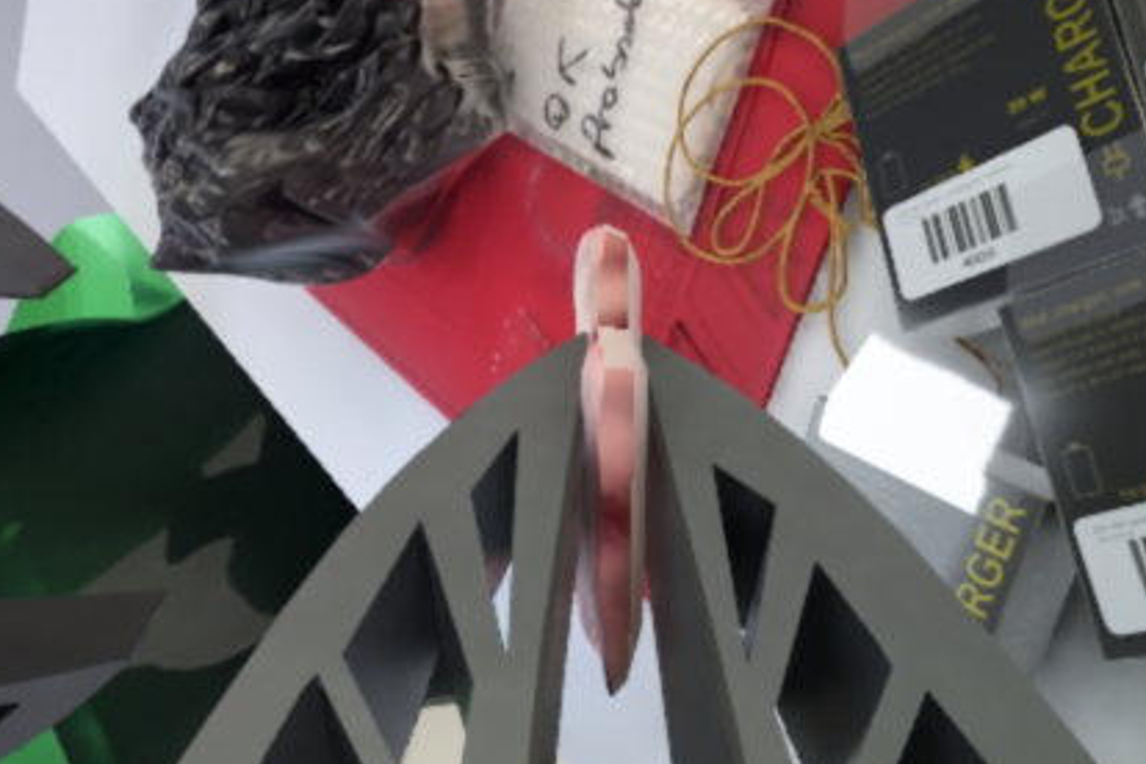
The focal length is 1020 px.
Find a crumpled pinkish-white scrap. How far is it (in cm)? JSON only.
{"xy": [621, 610], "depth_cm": 8.0}
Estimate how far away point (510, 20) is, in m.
0.474
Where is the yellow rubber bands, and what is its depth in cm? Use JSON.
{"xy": [823, 206], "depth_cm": 34.1}
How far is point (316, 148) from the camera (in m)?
0.437
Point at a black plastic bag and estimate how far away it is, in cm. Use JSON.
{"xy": [261, 173], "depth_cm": 42.9}
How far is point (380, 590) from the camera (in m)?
0.070
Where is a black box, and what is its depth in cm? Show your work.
Pixel: (978, 12)
Edges: (853, 125), (1131, 58)
Apparent size = √((1131 - 853)² + (125 - 58)²) = 286 px
True size ≈ 7.5 cm
Distance from the camera = focal length × true size / apparent size = 1020 × 7.5 / 286 = 26.7 cm
